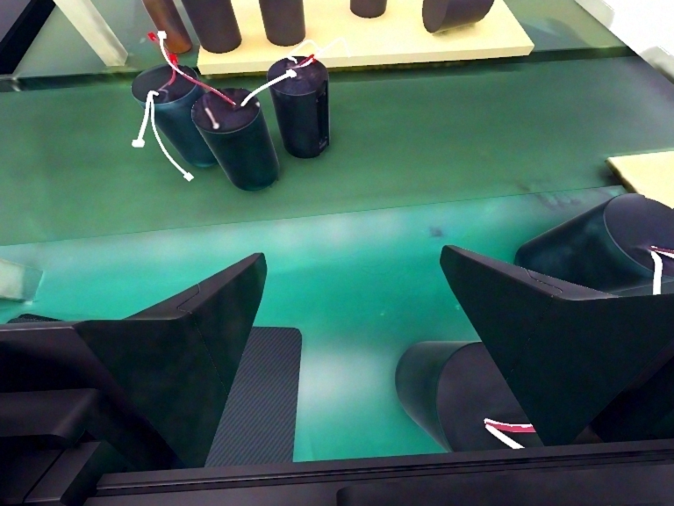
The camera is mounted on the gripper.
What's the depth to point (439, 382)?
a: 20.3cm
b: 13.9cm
b
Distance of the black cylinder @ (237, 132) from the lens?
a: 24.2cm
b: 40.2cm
a
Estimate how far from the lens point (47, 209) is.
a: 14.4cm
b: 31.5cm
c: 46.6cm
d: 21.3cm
b
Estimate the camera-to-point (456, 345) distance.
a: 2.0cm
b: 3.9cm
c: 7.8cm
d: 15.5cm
d
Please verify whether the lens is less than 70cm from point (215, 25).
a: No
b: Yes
b
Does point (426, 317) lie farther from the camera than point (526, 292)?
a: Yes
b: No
a
